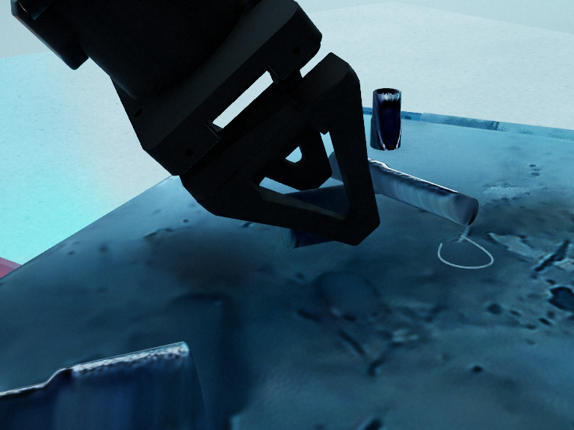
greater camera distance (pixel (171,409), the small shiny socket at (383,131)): the small shiny socket at (383,131)
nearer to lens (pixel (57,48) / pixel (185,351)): pixel (185,351)
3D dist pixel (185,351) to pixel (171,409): 1.5 cm
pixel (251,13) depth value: 23.5 cm
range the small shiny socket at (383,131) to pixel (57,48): 22.2 cm
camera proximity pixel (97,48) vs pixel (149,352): pixel (149,352)
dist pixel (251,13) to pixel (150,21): 3.3 cm
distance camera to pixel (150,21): 22.3 cm
